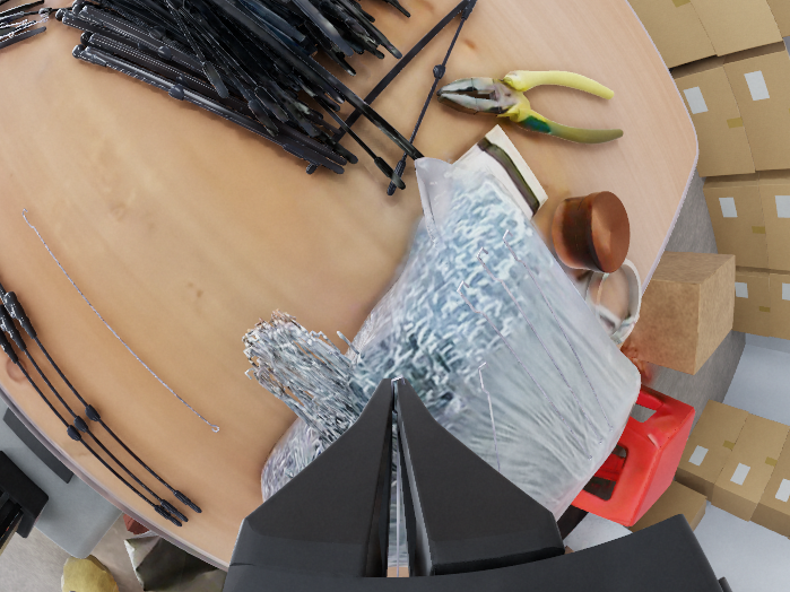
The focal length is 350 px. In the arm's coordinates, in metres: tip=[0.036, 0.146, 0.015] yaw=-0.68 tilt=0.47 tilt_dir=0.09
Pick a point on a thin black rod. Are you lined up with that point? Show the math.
Thin black rod: pixel (248, 22)
Where the gripper would land: (384, 381)
Error right in the picture: about -0.053 m
Error up in the picture: about 0.161 m
Picture right, in the arm's axes = (cos(yaw), sin(yaw)) = (cos(-0.68), sin(-0.68)) = (0.778, -0.629)
Picture up, in the arm's axes = (-sin(yaw), cos(yaw)) = (0.629, 0.778)
Move = error right * picture right + error up * picture up = -0.053 * (0.778, -0.629) + 0.161 * (0.629, 0.778) = (0.060, 0.159) m
New position = tip + move = (0.036, 0.146) + (0.060, 0.159) = (0.096, 0.305) m
Length of the move = sqrt(0.060^2 + 0.159^2) = 0.170 m
Lined up (within 0.02 m)? 0.170 >= 0.02, so no
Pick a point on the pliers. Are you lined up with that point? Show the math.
Pliers: pixel (510, 103)
Where the gripper would land: (384, 381)
Error right in the picture: about 0.114 m
Error up in the picture: about 0.146 m
Picture right, in the arm's axes = (cos(yaw), sin(yaw)) = (cos(-0.68), sin(-0.68)) = (0.778, -0.629)
Picture up, in the arm's axes = (-sin(yaw), cos(yaw)) = (0.629, 0.778)
Move = error right * picture right + error up * picture up = 0.114 * (0.778, -0.629) + 0.146 * (0.629, 0.778) = (0.181, 0.042) m
New position = tip + move = (0.036, 0.146) + (0.181, 0.042) = (0.217, 0.188) m
Length of the move = sqrt(0.181^2 + 0.042^2) = 0.186 m
Lined up (within 0.02 m)? 0.186 >= 0.02, so no
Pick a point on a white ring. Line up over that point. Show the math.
White ring: pixel (635, 285)
Where the gripper would land: (384, 381)
Error right in the picture: about 0.271 m
Error up in the picture: about 0.013 m
Picture right, in the arm's axes = (cos(yaw), sin(yaw)) = (cos(-0.68), sin(-0.68)) = (0.778, -0.629)
Picture up, in the arm's axes = (-sin(yaw), cos(yaw)) = (0.629, 0.778)
Move = error right * picture right + error up * picture up = 0.271 * (0.778, -0.629) + 0.013 * (0.629, 0.778) = (0.219, -0.160) m
New position = tip + move = (0.036, 0.146) + (0.219, -0.160) = (0.255, -0.014) m
Length of the move = sqrt(0.219^2 + (-0.160)^2) = 0.271 m
Already lined up (within 0.02 m)? 0.271 >= 0.02, so no
